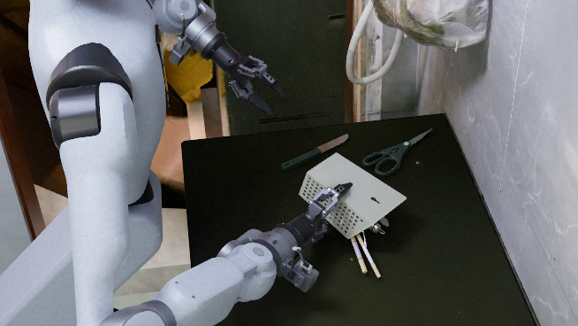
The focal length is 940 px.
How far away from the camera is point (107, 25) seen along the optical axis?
4.950 ft

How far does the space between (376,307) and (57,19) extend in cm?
75.3

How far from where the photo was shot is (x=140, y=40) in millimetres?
1523

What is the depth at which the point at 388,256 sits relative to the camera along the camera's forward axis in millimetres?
1807

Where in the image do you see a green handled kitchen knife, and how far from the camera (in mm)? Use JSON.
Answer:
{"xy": [328, 146], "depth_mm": 2059}

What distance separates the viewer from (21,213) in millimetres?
2472

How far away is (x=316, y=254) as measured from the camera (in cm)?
181.7

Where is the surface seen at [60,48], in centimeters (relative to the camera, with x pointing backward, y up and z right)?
(-145.8, 17.9, -35.7)

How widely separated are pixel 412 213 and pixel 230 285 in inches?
20.78

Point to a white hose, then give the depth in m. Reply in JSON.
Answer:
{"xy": [396, 44], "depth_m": 2.133}

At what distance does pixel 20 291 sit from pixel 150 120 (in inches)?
21.77

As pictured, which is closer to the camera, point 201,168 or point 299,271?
point 299,271

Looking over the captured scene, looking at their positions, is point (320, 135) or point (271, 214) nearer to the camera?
point (271, 214)

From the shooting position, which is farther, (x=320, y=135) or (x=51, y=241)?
(x=320, y=135)

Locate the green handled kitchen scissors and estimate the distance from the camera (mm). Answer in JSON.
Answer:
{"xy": [399, 149], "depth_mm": 2034}

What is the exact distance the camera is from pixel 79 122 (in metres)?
1.380

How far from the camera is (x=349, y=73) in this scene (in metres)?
2.192

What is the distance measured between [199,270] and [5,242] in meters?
1.210

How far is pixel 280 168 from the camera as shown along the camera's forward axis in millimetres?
2017

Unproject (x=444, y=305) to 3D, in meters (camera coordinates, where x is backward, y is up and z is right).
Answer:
(-1.710, -0.256, 0.280)

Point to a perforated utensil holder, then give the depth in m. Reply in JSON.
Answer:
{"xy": [323, 175], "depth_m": 1.814}
